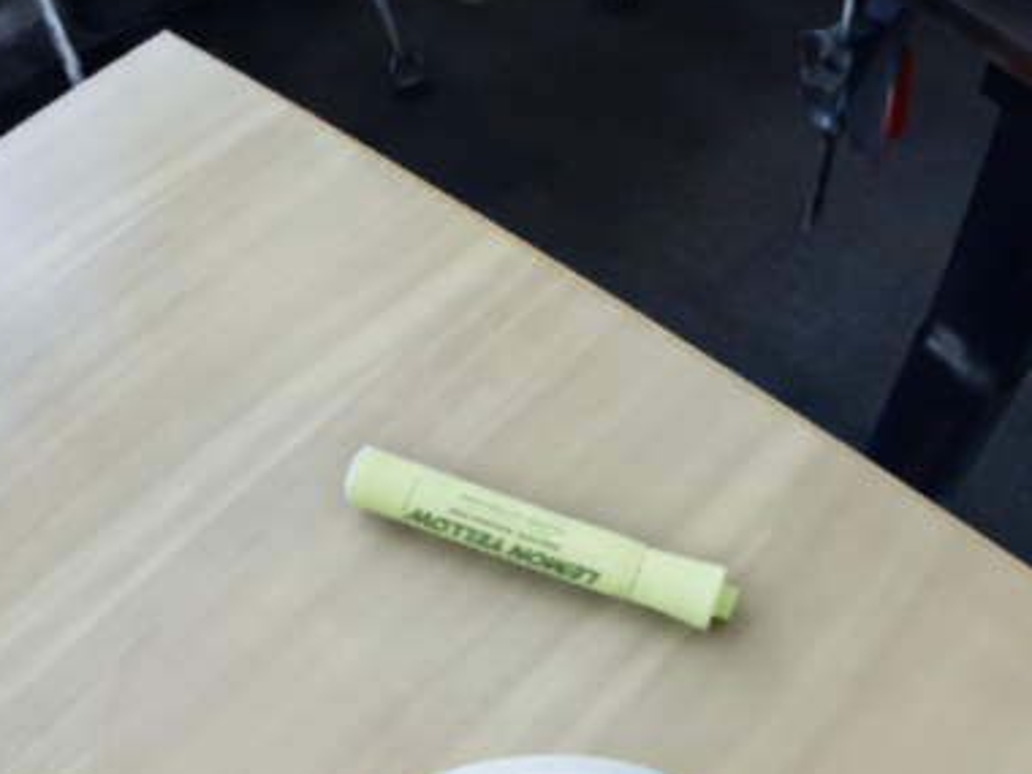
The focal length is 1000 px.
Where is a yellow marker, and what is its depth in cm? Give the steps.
Location: (403, 492)
Edge pixels: (347, 470), (637, 573)
Size in the image = sqrt((637 - 347)^2 + (573 - 470)^2) = 308 px
Physical size ≈ 9.1 cm
Depth = focal length * physical size / size in the image = 1000 * 9.1 / 308 = 29.5 cm
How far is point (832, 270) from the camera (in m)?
1.34
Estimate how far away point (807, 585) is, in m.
0.29
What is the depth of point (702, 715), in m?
0.27
